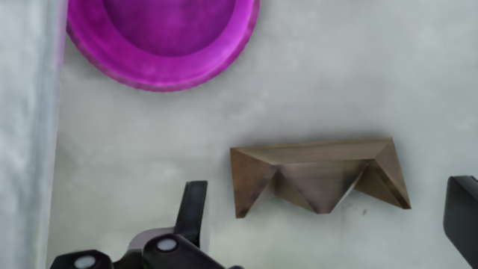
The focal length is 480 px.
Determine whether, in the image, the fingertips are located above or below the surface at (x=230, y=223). Above
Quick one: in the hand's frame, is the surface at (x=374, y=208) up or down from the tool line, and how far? 1.8 centimetres down
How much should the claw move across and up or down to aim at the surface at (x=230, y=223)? 3.3 centimetres to the left, then 2.4 centimetres down
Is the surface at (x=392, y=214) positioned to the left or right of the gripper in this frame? Right
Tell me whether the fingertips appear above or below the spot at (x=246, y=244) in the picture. Above
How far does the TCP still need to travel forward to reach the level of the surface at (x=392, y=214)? About 2.2 centimetres
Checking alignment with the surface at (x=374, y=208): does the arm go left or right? Right
